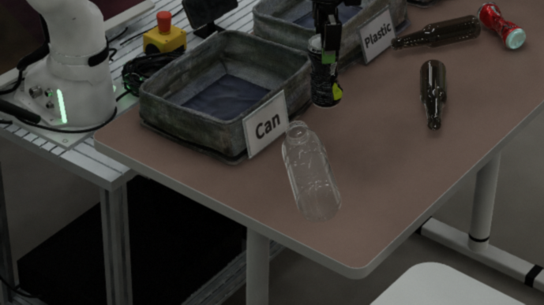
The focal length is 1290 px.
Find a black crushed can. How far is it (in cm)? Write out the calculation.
Location: (327, 95)
Opposite edges: (311, 71), (337, 69)
Size in pixels = √((337 - 311)² + (71 - 69)²) = 26 px
Actual size ≈ 4.9 cm
Depth = focal length · actual size / size in pixels = 1290 · 4.9 / 26 = 243.1 cm
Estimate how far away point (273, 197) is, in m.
2.251
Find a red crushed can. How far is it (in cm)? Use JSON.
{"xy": [493, 16], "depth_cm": 271.8}
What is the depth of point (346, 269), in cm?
210.9
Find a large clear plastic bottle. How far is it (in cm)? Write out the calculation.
Location: (297, 141)
Opposite edges: (289, 178), (329, 164)
Size in pixels = √((329 - 289)² + (178 - 164)²) = 42 px
Actual size ≈ 7.4 cm
Depth = focal length · actual size / size in pixels = 1290 · 7.4 / 42 = 227.3 cm
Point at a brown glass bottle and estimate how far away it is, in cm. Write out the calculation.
Location: (449, 27)
Opposite edges: (391, 45), (480, 25)
Size in pixels = √((480 - 391)² + (45 - 25)²) = 91 px
Actual size ≈ 19.8 cm
Depth = focal length · actual size / size in pixels = 1290 · 19.8 / 91 = 280.7 cm
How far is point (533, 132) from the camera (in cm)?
395.3
